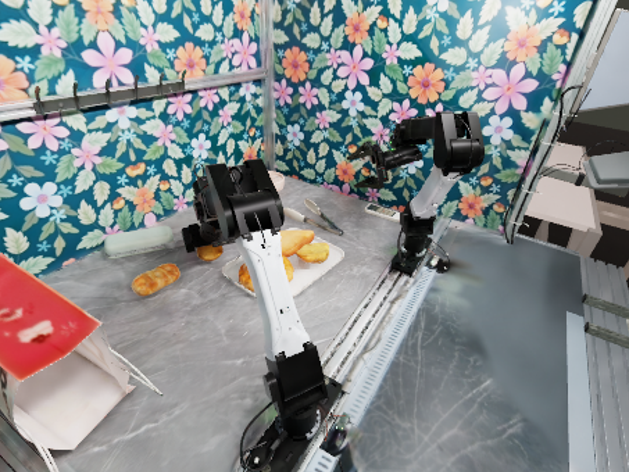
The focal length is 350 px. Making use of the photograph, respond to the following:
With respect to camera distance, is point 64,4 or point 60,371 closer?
point 60,371

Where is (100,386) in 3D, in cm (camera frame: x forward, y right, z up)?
(66.2, -38.8, -27.6)

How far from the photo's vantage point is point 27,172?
2.774 ft

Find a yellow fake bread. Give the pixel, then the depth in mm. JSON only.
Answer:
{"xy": [314, 251], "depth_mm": 951}

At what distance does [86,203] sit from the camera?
38.63 inches

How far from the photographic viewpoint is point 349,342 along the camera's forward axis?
76.6cm

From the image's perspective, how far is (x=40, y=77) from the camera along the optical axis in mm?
806

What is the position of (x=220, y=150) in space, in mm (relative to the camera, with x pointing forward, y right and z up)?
(1329, -346, 321)

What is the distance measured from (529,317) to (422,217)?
36.4 centimetres

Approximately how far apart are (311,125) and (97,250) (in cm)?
85.8

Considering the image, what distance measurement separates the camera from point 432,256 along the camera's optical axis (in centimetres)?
105.4

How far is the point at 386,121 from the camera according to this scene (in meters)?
1.229

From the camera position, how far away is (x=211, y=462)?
0.561 metres

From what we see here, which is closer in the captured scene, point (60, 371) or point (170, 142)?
point (60, 371)

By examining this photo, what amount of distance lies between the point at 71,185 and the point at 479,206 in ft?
4.014

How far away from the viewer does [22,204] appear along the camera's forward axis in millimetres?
858

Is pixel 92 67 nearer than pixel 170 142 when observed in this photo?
Yes

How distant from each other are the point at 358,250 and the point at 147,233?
0.610m
